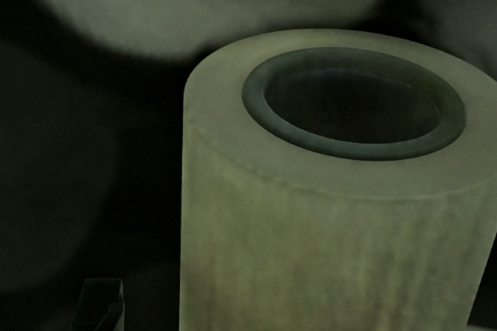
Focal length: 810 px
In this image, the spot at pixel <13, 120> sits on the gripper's left.
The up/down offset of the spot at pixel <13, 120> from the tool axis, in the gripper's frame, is 0.036 m up.
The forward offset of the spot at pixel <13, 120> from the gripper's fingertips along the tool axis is 0.008 m.
